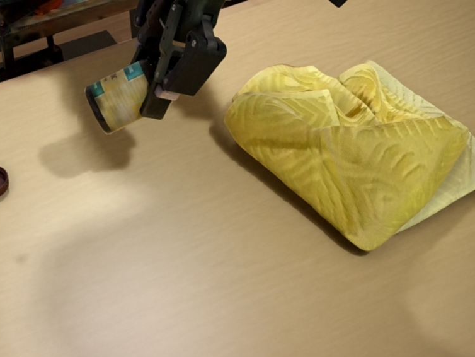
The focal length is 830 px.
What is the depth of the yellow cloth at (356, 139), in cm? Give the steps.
Real size ≈ 23.1 cm
Endpoints: (271, 65), (438, 210)
Apparent size = √((438 - 271)² + (210 - 65)²) = 221 px
Distance = focal length · real size / apparent size = 830 · 23.1 / 221 = 86.8 cm
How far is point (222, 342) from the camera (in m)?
0.70
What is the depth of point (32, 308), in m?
0.74
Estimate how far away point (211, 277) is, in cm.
75.3
